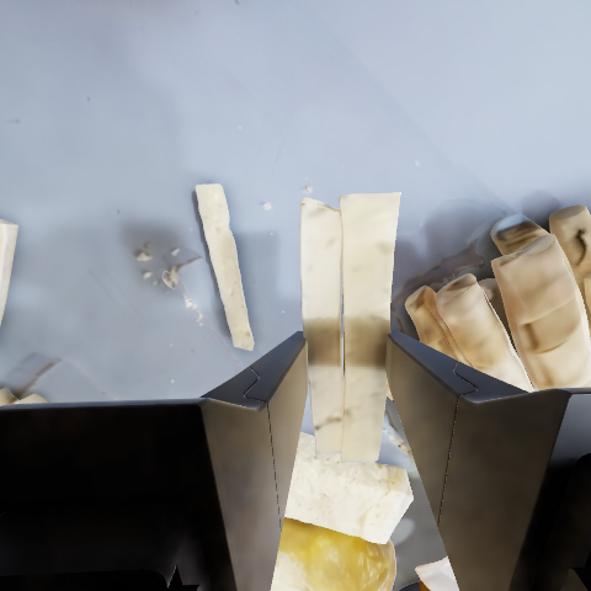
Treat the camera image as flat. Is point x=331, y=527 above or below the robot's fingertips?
Point x=331, y=527 appears below the robot's fingertips in the camera image.

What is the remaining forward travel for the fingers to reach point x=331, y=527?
Around 5.0cm to go.

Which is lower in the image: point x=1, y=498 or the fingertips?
Point x=1, y=498 is lower in the image.

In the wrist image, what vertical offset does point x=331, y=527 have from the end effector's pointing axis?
Around 17.9cm down, I think.

